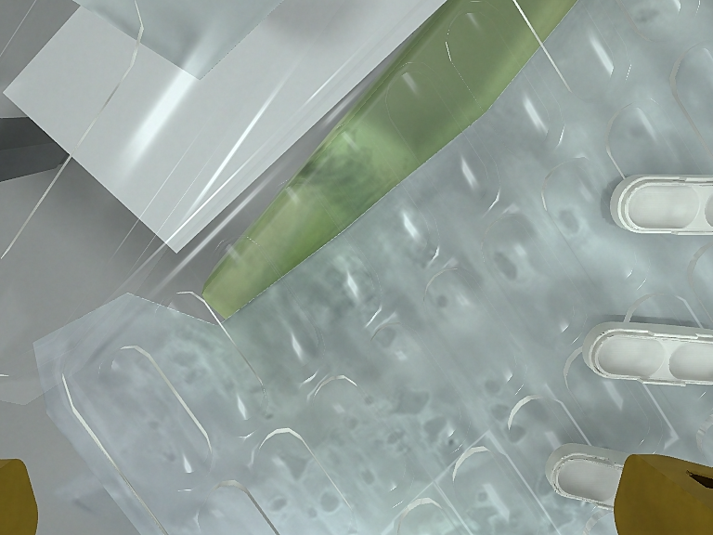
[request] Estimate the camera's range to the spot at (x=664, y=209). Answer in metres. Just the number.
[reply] 0.24
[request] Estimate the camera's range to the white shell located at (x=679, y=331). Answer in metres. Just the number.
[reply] 0.25
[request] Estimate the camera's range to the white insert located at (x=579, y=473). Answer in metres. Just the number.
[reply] 0.27
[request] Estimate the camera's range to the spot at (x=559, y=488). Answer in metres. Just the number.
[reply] 0.26
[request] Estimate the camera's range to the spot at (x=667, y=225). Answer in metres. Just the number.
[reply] 0.24
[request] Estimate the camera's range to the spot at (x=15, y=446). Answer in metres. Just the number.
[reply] 0.79
